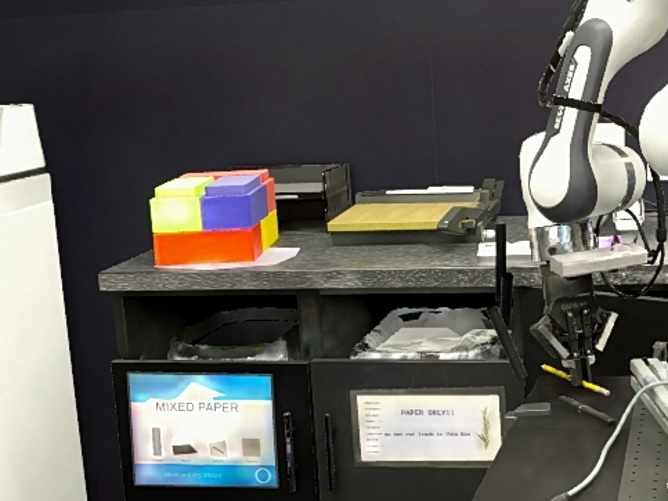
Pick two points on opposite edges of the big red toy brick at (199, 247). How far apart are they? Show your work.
Actual size ~ 20.8 cm
Endpoints: (155, 252), (262, 241)
Size in pixels = sqrt((262 - 155)**2 + (252 - 241)**2) = 108 px
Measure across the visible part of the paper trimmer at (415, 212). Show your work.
Actual size ~ 34.2 cm
Endpoints: (339, 214), (499, 210)
Size in pixels = sqrt((499 - 339)**2 + (214 - 210)**2) = 160 px
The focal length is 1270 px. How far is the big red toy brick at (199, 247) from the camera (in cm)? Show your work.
Distance from the camera = focal length * actual size / size in pixels = 1270 * 20.8 / 108 = 244.6 cm
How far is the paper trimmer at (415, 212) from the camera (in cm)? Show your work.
Distance from the camera = focal length * actual size / size in pixels = 1270 * 34.2 / 160 = 271.5 cm
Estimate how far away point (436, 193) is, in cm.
276.5
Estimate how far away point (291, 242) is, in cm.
266.0
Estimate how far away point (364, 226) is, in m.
2.529
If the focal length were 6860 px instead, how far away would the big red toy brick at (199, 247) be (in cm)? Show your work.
Distance from the camera = focal length * actual size / size in pixels = 6860 * 20.8 / 108 = 1321.2 cm
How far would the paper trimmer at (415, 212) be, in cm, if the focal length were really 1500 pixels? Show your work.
Distance from the camera = focal length * actual size / size in pixels = 1500 * 34.2 / 160 = 320.6 cm
